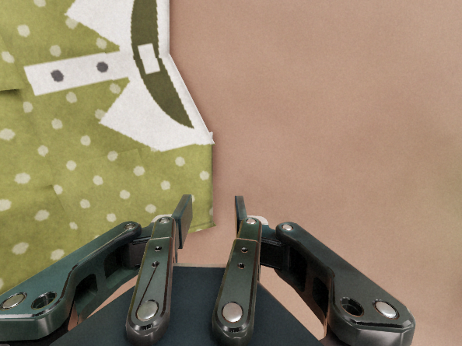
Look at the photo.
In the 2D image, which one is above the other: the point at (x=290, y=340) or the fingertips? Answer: The fingertips.
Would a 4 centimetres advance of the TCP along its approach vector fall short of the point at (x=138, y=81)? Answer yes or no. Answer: No.
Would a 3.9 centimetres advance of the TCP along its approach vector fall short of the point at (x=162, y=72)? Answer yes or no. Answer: No.
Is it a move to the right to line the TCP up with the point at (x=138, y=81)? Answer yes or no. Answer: No.
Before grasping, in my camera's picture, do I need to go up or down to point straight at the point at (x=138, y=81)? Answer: Up.
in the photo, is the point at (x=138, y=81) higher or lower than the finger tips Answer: Higher.
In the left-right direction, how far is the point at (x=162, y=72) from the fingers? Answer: Left: 4 centimetres.
